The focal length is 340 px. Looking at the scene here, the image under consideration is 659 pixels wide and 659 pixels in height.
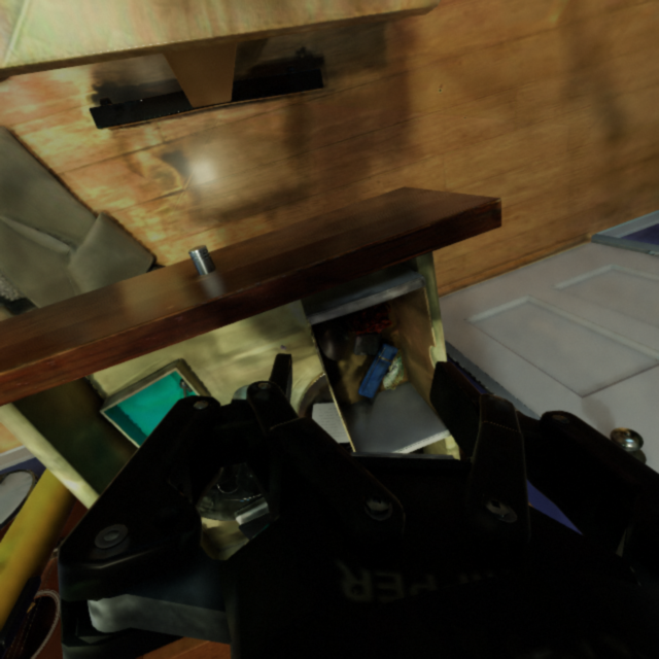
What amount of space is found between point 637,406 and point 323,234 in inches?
37.66

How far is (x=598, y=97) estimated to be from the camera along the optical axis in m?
1.316

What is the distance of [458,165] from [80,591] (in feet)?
4.910

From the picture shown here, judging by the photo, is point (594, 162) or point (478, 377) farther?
point (594, 162)

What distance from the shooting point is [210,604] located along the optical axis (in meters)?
0.061

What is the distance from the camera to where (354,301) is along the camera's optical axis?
0.224 meters

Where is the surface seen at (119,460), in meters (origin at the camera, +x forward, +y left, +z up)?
(0.291, 0.178, -0.112)

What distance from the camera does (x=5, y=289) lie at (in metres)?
1.075

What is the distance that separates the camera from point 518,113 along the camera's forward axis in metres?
1.266

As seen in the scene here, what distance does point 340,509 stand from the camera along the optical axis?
69 mm

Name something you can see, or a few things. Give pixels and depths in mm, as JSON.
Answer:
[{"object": "blue lighter", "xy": [366, 389], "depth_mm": 333}]

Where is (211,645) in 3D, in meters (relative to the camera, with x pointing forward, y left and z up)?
(0.280, 0.096, -0.258)

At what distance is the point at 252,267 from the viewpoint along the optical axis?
205 mm

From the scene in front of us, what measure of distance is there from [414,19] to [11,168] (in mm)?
1255

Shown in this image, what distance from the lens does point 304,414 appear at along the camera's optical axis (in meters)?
0.359

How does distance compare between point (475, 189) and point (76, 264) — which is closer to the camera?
point (76, 264)

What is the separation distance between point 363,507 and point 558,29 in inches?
68.09

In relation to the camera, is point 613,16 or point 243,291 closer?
point 243,291
